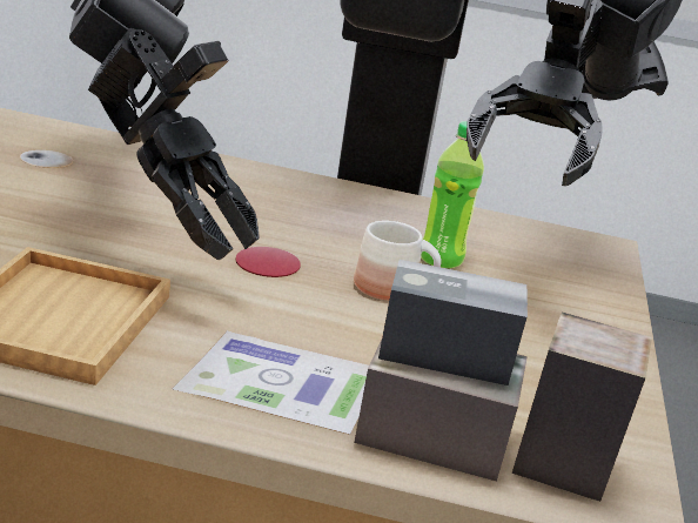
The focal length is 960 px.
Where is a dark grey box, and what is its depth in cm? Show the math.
Location: (417, 334)
Edge pixels: (387, 309), (521, 335)
Apparent size = sqrt((521 - 387)^2 + (335 - 309)^2) = 136 px
True size: about 13.1 cm
Distance from the camera = focal length * true size / apparent size = 960 * 13.1 / 136 = 92.5 cm
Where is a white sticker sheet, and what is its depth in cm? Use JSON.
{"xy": [297, 393], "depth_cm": 104.9}
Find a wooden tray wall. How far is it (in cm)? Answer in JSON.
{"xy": [141, 277], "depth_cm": 118.4}
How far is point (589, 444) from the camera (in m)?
0.933
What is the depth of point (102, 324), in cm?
110.4
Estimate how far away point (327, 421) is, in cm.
101.1
